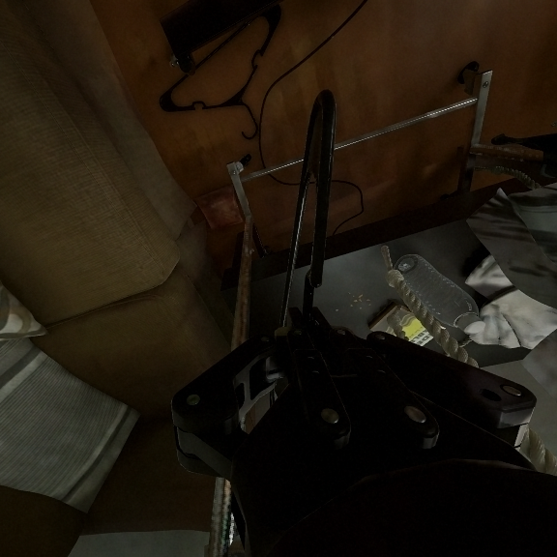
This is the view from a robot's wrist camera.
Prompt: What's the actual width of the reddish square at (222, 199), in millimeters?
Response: 128 mm.

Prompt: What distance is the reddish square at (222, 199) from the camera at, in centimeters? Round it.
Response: 84 cm.

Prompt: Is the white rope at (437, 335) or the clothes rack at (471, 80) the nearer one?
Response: The white rope.

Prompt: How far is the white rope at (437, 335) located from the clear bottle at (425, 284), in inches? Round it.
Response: 10 in.

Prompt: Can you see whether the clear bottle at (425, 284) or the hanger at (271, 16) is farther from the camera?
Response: The hanger.

